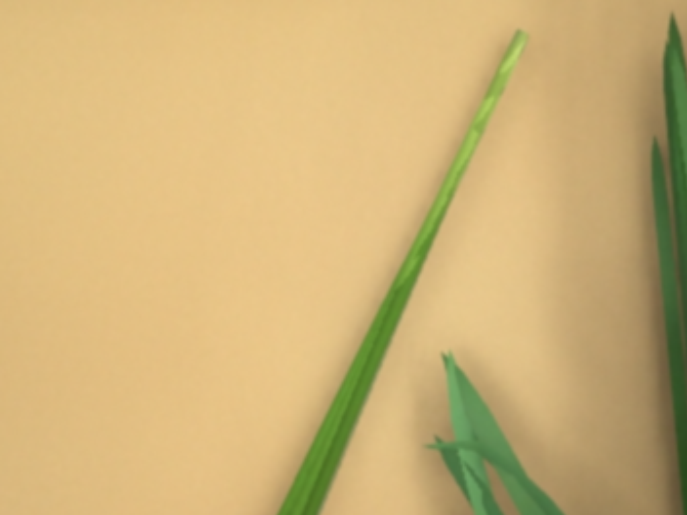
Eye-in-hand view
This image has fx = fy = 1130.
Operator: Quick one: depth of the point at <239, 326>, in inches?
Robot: Approximately 9.9 inches.
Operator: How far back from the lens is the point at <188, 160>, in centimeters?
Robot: 26.4 centimeters, roughly.
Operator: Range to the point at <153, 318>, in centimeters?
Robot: 25.0 centimeters.
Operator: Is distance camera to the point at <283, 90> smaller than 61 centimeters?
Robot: yes
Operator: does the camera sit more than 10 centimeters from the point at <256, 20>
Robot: yes
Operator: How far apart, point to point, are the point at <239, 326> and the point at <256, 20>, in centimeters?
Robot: Around 7.9 centimeters.
